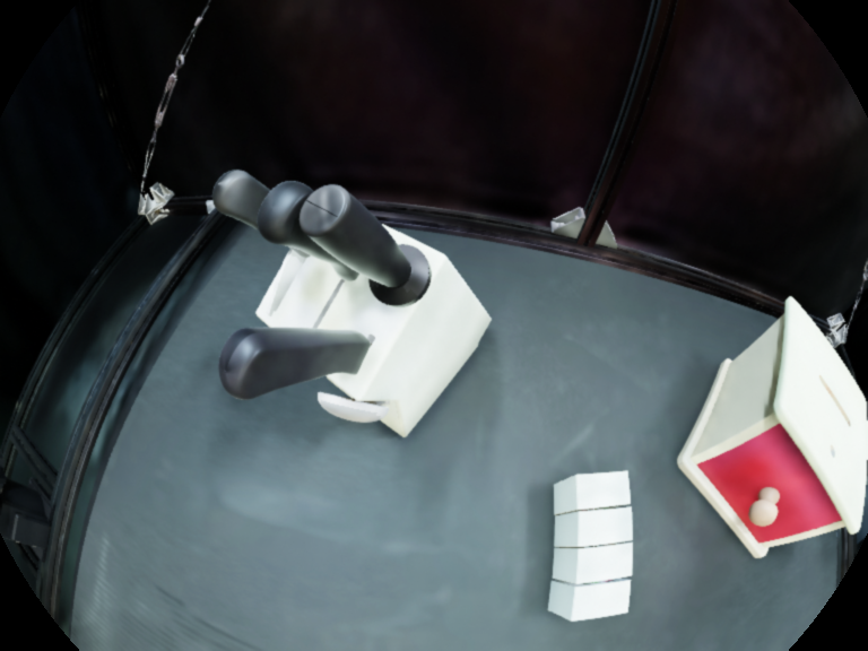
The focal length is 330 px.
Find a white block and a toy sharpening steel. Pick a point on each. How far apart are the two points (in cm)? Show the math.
White block: pixel (596, 534), depth ≈ 14.5 cm
Toy sharpening steel: pixel (326, 209), depth ≈ 7.1 cm
Difference in the image plane ≈ 18.5 cm
Depth difference = 14.5 - 7.1 = 7.4 cm
Straight-line distance = √(difference in the image plane² + depth difference²) = √(18.5² + 7.4²) = 19.9 cm
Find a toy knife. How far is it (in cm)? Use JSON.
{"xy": [250, 365], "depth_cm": 6.9}
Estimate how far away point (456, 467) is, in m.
0.204
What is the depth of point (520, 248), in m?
0.333
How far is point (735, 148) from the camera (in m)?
0.194
